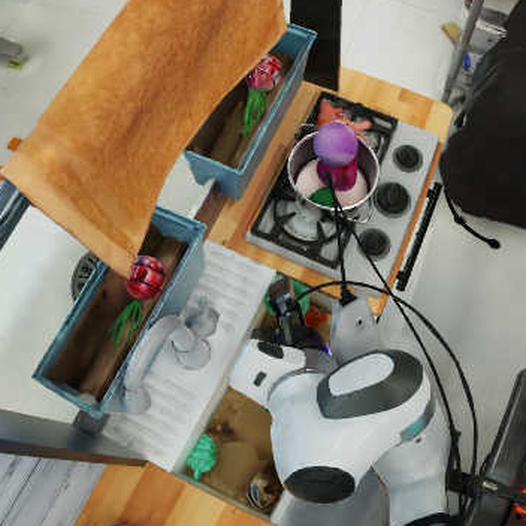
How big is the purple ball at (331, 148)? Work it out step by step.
Real size ≈ 5.9 cm
Edge pixels: (320, 159), (351, 129)
Size in the image = √((351 - 320)² + (159 - 129)²) = 43 px
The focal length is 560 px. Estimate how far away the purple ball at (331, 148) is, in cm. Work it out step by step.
Depth = focal length × real size / size in the image = 560 × 5.9 / 43 = 76.8 cm
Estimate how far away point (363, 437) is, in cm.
49.0
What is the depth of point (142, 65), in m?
0.37
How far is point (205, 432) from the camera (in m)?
0.84
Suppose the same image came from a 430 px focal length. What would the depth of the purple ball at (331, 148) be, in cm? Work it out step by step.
Depth = focal length × real size / size in the image = 430 × 5.9 / 43 = 59.0 cm
